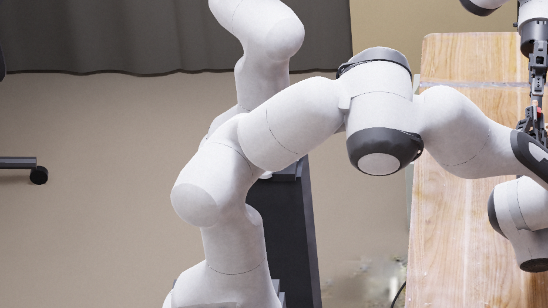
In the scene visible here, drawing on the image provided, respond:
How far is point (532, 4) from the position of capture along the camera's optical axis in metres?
3.04

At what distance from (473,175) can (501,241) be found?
18.20 inches

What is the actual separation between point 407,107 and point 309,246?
3.109 ft

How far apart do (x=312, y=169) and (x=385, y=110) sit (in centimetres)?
225.2

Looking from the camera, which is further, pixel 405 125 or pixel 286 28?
pixel 286 28

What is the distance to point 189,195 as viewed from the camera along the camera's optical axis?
2.55 metres

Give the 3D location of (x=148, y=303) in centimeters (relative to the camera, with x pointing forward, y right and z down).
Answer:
(422.8, -34.5, 41.1)

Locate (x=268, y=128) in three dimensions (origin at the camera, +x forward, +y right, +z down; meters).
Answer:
(2.479, -0.009, -0.041)

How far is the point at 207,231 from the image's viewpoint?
2.66m

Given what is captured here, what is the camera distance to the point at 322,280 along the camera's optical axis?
166.93 inches

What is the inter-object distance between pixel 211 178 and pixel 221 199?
3.8 cm

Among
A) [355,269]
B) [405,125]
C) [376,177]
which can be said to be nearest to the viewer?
[405,125]

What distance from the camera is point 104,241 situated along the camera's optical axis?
14.647 feet

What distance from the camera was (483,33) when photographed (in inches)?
140.35

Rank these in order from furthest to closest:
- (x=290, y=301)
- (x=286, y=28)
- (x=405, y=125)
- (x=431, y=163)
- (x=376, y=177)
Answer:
(x=376, y=177) > (x=290, y=301) > (x=431, y=163) > (x=286, y=28) > (x=405, y=125)

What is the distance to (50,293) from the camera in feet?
14.11

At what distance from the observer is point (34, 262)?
441.5 cm

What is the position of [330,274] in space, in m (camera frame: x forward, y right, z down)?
(4.255, 0.158, 0.336)

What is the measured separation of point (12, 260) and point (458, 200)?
5.835ft

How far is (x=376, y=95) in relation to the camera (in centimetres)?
242.1

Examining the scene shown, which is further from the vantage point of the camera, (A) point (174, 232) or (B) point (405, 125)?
(A) point (174, 232)

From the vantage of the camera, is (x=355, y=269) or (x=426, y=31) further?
(x=426, y=31)

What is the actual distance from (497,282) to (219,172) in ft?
2.06
